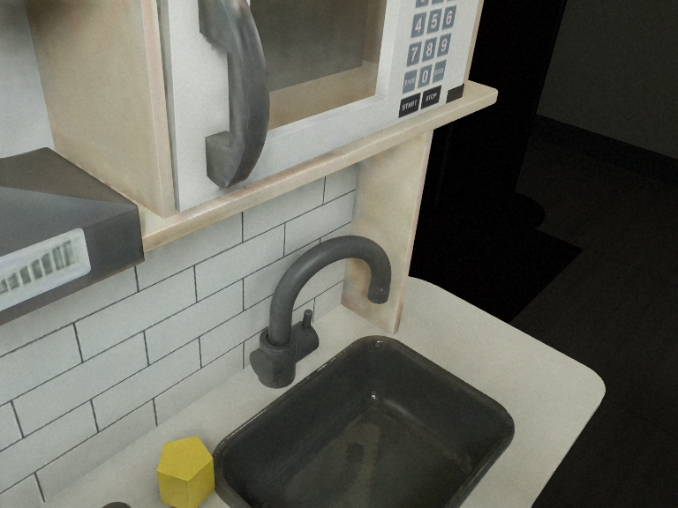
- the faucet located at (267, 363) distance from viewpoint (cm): 53.4
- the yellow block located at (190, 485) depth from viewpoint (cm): 43.1
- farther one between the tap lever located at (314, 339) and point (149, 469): tap lever located at (314, 339)
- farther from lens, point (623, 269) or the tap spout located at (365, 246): point (623, 269)
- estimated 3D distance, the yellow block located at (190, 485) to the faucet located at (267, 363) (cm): 13.2
